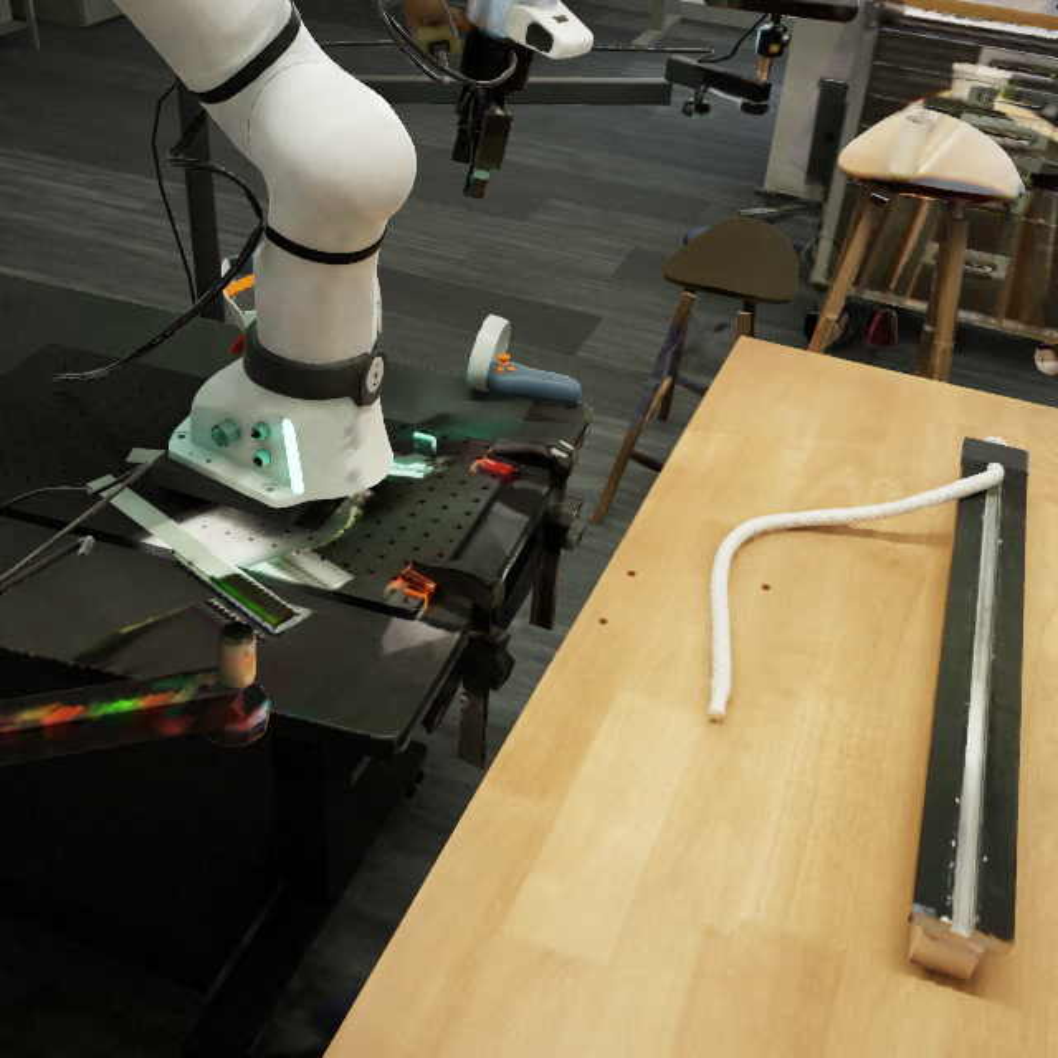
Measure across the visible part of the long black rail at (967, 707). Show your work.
Actual span ≈ 7.5 cm
Endpoints: (930, 706), (1021, 710)
Span in pixels = sqrt((1021 - 930)^2 + (710 - 706)^2) = 91 px
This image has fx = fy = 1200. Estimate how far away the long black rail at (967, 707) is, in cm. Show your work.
Depth = focal length * actual span / span in pixels = 1200 * 7.5 / 91 = 98.9 cm
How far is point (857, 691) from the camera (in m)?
1.069
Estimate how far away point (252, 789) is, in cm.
165.7
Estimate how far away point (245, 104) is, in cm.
98.7
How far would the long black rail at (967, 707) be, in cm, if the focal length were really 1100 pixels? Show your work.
Depth = focal length * actual span / span in pixels = 1100 * 7.5 / 91 = 90.7 cm
